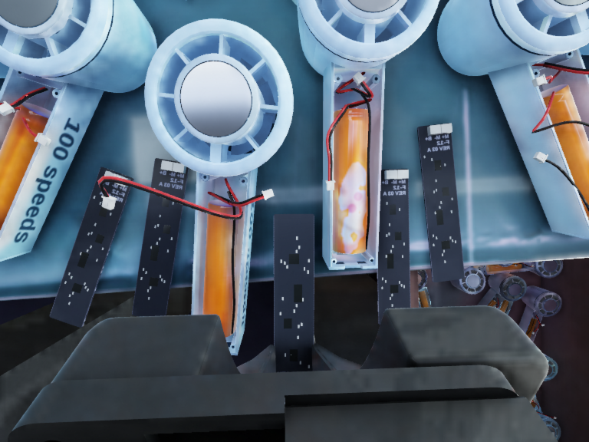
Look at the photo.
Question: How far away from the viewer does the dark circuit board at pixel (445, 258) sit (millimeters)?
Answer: 186 millimeters

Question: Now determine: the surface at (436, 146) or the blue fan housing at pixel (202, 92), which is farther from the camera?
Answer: the surface at (436, 146)

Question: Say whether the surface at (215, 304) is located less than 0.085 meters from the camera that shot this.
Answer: no

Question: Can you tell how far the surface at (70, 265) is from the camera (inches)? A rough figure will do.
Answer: 7 inches

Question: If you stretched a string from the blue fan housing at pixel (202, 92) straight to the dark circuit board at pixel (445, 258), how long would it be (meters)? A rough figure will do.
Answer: 0.16 meters

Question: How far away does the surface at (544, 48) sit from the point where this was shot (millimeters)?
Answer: 128 millimeters

